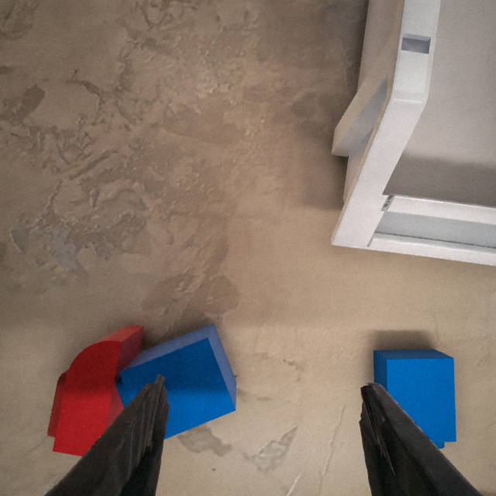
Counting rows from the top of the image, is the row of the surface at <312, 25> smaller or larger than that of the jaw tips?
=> smaller
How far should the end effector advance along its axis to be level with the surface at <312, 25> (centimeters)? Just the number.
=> 14.9
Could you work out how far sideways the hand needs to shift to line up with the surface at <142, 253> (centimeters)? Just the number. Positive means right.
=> -5.8
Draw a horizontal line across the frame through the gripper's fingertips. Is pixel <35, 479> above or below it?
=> below
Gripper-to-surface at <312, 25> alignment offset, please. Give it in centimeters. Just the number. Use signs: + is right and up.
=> (2.7, 10.4)
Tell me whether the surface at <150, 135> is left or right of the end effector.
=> left
